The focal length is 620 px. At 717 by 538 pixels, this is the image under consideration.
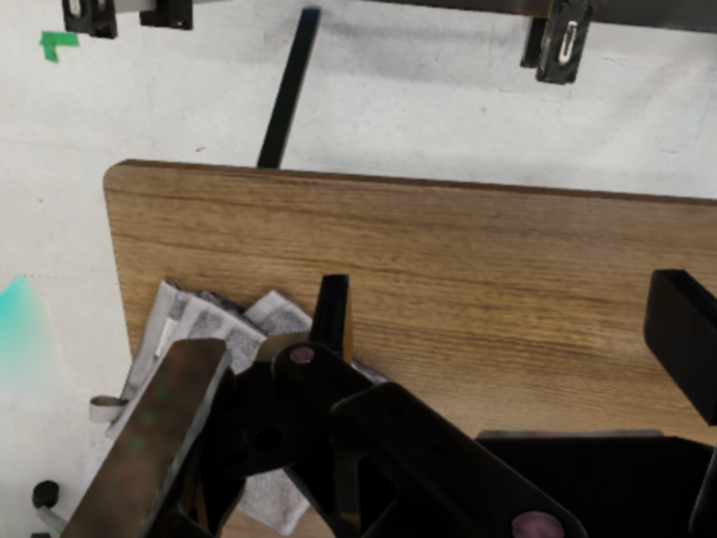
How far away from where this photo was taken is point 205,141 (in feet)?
3.81

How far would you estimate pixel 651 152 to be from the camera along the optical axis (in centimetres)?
103.7

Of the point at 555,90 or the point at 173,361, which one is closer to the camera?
the point at 173,361

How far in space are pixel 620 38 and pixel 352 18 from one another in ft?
1.43

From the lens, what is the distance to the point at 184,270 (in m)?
0.45

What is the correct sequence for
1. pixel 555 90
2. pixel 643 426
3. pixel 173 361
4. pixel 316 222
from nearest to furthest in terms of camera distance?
pixel 173 361, pixel 316 222, pixel 643 426, pixel 555 90

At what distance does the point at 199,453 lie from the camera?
99mm

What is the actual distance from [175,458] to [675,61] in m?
1.09

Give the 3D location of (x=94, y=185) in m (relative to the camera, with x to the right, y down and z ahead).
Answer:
(-0.530, -0.168, 1.240)

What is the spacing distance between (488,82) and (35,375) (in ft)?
4.04

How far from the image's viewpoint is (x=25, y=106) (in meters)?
1.19

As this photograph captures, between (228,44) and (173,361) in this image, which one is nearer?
(173,361)

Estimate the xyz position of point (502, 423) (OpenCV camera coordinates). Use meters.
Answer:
(0.109, 0.116, 0.467)

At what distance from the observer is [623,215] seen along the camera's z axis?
15.04 inches

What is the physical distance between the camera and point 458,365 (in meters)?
0.45

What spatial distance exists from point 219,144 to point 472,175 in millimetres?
477

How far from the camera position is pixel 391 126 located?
109.0cm

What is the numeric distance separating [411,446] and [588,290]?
0.35 metres

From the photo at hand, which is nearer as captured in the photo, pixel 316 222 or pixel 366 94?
pixel 316 222

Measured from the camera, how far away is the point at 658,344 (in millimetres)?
155

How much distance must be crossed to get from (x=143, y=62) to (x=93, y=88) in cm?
11.8

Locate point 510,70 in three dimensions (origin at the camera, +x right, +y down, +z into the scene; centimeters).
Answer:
(25.5, -33.3, 101.6)

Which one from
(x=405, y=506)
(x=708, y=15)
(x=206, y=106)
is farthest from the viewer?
(x=206, y=106)
